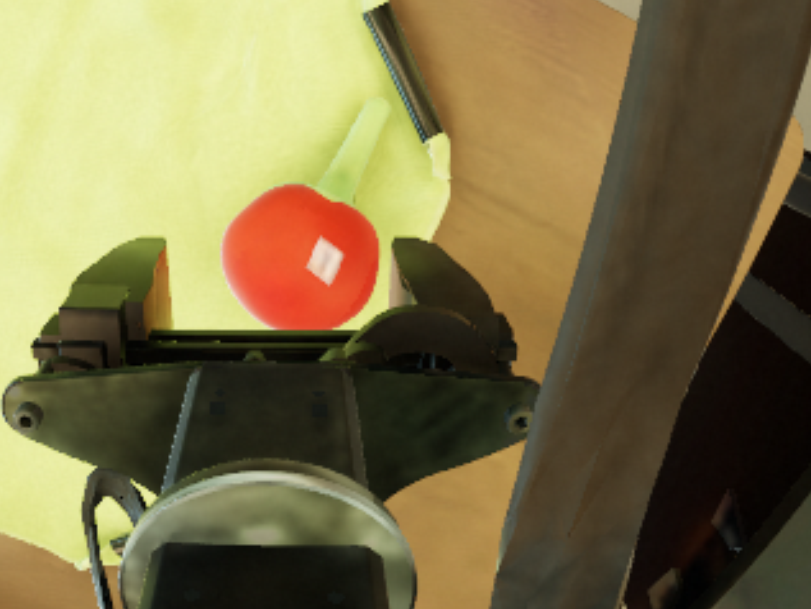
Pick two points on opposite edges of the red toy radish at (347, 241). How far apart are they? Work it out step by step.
True size ≈ 4.1 cm
Edges: (294, 181), (377, 276)
Size in pixels = sqrt((377 - 294)^2 + (276 - 181)^2) = 126 px
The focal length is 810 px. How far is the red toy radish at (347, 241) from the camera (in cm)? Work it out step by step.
Distance from the camera = focal length * true size / size in pixels = 810 * 4.1 / 126 = 26.4 cm
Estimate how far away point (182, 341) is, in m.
0.163
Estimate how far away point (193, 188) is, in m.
0.293
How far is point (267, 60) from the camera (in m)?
0.280
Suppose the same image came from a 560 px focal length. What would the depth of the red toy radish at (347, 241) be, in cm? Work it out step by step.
Distance from the camera = focal length * true size / size in pixels = 560 * 4.1 / 126 = 18.2 cm
